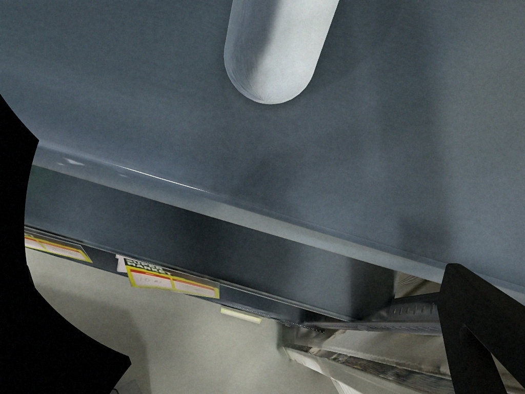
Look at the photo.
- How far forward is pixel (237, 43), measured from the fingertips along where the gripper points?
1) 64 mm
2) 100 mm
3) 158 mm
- 1
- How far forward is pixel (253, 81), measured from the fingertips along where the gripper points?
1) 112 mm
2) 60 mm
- 2
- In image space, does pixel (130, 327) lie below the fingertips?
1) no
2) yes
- 2
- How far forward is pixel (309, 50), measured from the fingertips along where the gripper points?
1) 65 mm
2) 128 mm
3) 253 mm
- 1
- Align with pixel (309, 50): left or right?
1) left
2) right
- 2
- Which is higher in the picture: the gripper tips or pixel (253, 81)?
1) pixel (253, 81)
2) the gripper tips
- 1
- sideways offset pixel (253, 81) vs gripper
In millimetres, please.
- 3 mm to the right
